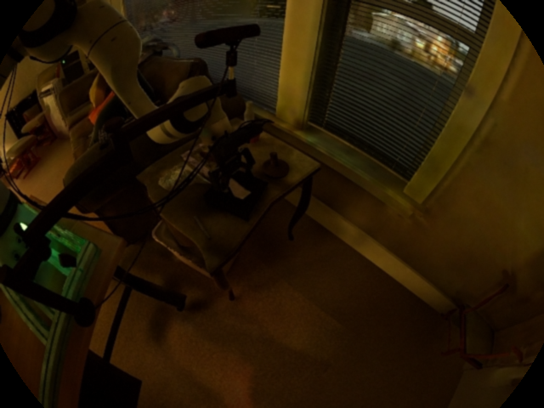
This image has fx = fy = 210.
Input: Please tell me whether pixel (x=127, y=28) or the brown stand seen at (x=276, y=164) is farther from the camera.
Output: The brown stand seen at (x=276, y=164).
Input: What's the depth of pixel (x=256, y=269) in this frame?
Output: 113.2 cm.
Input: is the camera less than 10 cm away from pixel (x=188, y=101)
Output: No.
